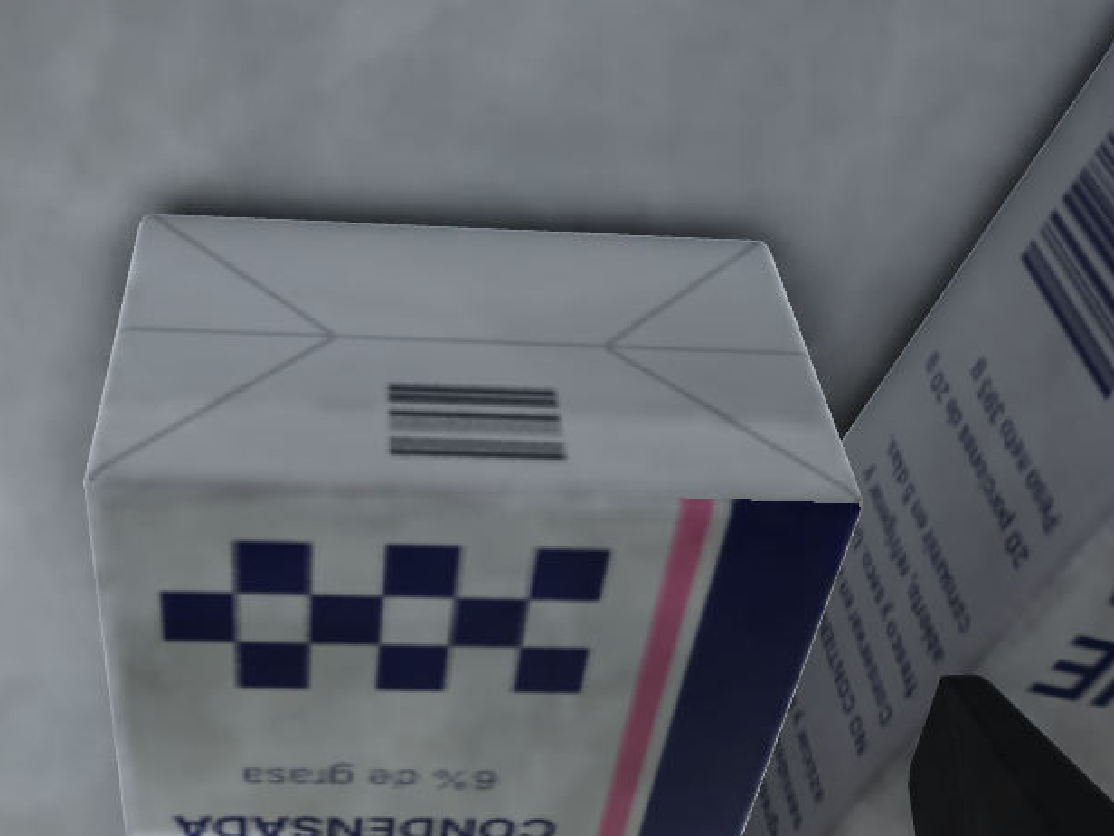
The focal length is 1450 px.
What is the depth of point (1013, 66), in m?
0.13
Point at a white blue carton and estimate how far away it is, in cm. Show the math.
Pixel: (590, 551)
Opposite edges: (107, 677), (788, 707)
Span in the image = sqrt((788 - 107)**2 + (707 - 677)**2) = 682 px
True span ~ 6.0 cm
Distance from the camera = focal length * true span / span in the image = 1450 * 6.0 / 682 = 12.8 cm
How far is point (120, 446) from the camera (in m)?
0.11
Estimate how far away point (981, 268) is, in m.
0.14
